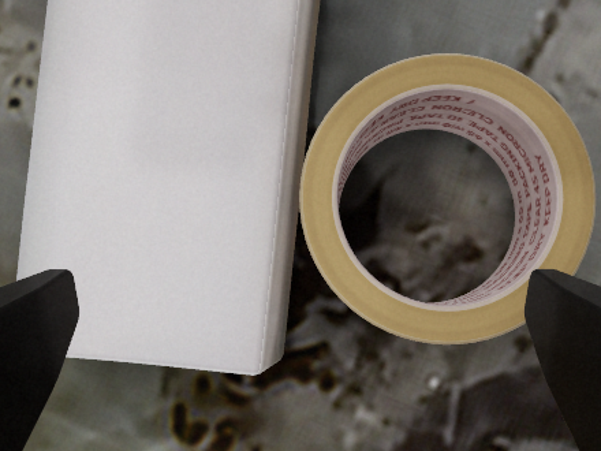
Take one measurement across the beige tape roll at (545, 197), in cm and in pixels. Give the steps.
Real span ≈ 9.7 cm
Edges: (342, 300), (549, 94)
Span in pixels = sqrt((549 - 342)^2 + (300 - 94)^2) = 292 px
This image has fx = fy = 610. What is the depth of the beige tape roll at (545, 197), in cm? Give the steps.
Distance = focal length * real span / span in pixels = 610 * 9.7 / 292 = 20.3 cm
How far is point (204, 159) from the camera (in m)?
0.21
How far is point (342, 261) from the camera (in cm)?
20.4
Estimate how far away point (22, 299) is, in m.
0.10
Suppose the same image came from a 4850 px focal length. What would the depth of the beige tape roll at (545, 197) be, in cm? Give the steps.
Distance = focal length * real span / span in pixels = 4850 * 9.7 / 292 = 161.1 cm
